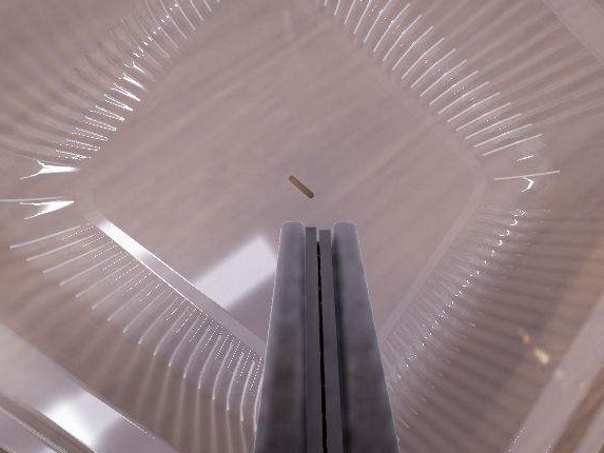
- Tell me how far it is between the surface at [309, 249] and the surface at [355, 437]. Answer in centimetres. Use a full sentence.
- The surface at [309, 249] and the surface at [355, 437] are 3.8 cm apart.
- Estimate depth: the surface at [337, 325]. Answer in centimetres. Use a full sentence.
- From the viewpoint of this photo, the surface at [337, 325] is 10.2 cm away.
- Please verify whether the lens is less than 5.4 cm from the surface at [355, 437]. (yes/no)
- No.
- Calculate the distance from the surface at [366, 451] to the surface at [337, 325]. Answer in centimetres. Reply in plain English.
- Straight-line distance, the surface at [366, 451] to the surface at [337, 325]: 2.4 cm.
- How far back from the lens is the surface at [298, 223]? Answer in centimetres. Use a full sentence.
- The camera sees the surface at [298, 223] at a depth of 11.8 cm.
- How far from the camera would you say the surface at [366, 451] is? Answer in centimetres. Use a full sentence.
- The estimated depth of the surface at [366, 451] from the camera is 8.2 cm.
